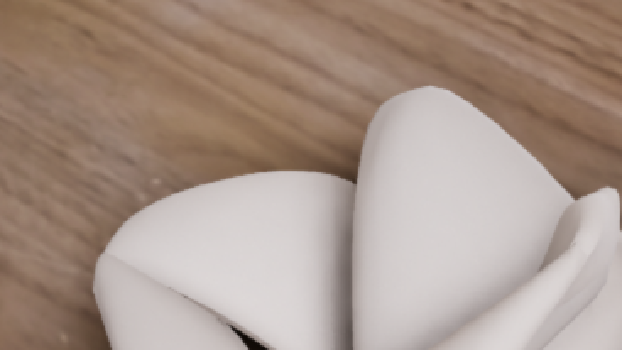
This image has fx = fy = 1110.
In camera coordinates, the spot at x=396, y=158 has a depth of 18.6 cm.
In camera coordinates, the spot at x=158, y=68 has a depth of 25.8 cm.
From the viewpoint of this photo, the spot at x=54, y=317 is 23.1 cm away.
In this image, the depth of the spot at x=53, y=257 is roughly 23.7 cm.
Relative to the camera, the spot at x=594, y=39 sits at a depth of 25.5 cm.
